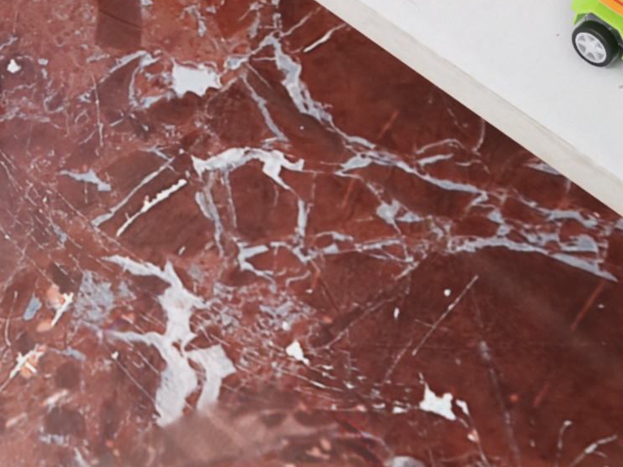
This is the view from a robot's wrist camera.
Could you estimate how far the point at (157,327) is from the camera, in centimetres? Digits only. 26.8
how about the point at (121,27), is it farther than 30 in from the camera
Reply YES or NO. NO
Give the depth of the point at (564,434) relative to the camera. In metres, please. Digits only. 0.240
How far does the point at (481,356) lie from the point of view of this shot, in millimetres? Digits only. 252
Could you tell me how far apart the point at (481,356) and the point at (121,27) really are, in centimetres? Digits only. 19.6
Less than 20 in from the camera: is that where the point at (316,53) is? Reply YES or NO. YES
